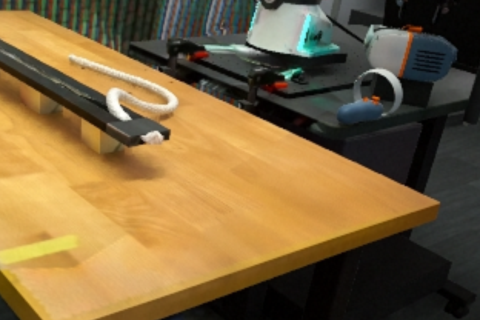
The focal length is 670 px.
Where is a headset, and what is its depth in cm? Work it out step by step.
Position in the image: (391, 48)
Endpoints: (366, 37), (450, 66)
Size in the image = √((450 − 366)² + (66 − 37)²) = 89 px
True size ≈ 17.2 cm
Depth = focal length × true size / size in the image = 670 × 17.2 / 89 = 129.5 cm
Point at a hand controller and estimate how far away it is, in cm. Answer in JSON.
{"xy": [376, 111], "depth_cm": 121.3}
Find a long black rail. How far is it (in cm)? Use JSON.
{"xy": [33, 77], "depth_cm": 99.5}
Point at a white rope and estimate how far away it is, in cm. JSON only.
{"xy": [120, 94], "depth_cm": 94.8}
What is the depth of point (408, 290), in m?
1.838
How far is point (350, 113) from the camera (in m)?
1.170
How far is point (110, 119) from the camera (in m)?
0.872
